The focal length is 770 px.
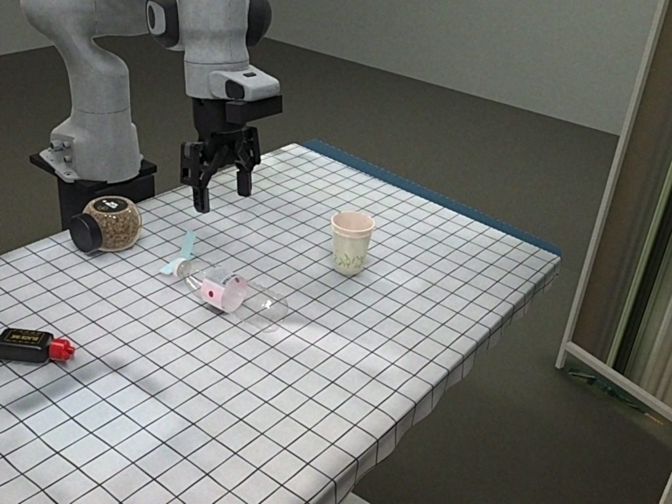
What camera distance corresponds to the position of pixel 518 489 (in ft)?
6.206

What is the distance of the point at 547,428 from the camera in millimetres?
2099

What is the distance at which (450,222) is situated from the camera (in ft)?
5.036

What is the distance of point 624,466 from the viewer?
78.46 inches

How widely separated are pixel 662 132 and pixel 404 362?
1163 mm

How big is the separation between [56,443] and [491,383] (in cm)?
155.1

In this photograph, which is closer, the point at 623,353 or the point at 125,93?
the point at 125,93

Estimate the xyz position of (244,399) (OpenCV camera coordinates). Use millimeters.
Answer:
(-121, 196, 1018)

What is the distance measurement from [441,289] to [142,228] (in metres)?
0.551

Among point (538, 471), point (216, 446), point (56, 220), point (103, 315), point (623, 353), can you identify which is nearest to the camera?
point (216, 446)

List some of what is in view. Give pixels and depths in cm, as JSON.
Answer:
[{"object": "black bottle", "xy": [36, 348], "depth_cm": 102.8}, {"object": "paper cup", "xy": [346, 227], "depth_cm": 133.9}, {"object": "clear jar", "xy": [121, 219], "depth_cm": 129.3}, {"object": "light blue strip", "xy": [192, 235], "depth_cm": 131.2}, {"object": "clear plastic water bottle", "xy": [236, 293], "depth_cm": 114.6}]

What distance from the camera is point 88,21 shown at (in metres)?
1.394

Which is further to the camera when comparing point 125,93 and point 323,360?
point 125,93

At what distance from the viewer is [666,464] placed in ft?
6.605

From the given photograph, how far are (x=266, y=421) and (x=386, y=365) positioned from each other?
21.1 cm

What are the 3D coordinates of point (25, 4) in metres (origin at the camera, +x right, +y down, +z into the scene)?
(-0.553, -0.439, 1.369)

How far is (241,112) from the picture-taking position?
100.5 centimetres

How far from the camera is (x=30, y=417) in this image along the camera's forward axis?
0.955 metres
